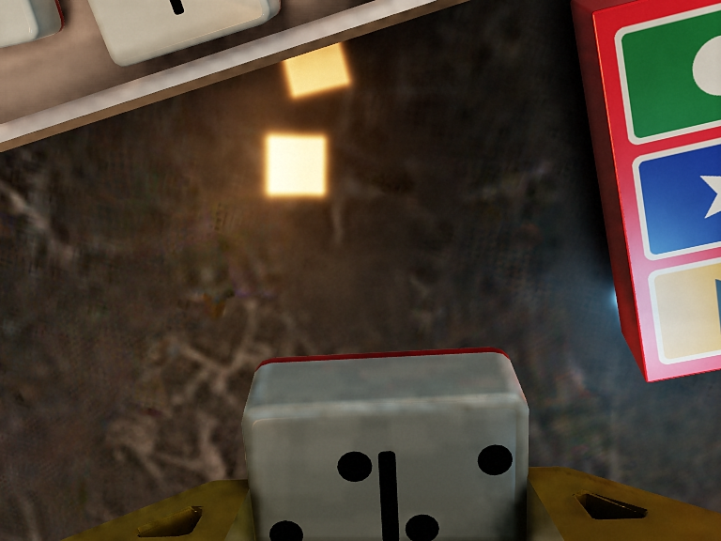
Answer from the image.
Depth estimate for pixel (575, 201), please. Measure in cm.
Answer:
16.0 centimetres, roughly.
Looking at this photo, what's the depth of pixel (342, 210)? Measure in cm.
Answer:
Depth: 16.3 centimetres.
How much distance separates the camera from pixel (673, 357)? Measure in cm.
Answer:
14.9 centimetres from the camera.
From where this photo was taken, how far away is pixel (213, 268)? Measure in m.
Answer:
Somewhere near 0.170 metres.
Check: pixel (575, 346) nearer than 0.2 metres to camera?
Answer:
Yes.
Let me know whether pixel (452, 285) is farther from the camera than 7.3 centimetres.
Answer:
Yes.
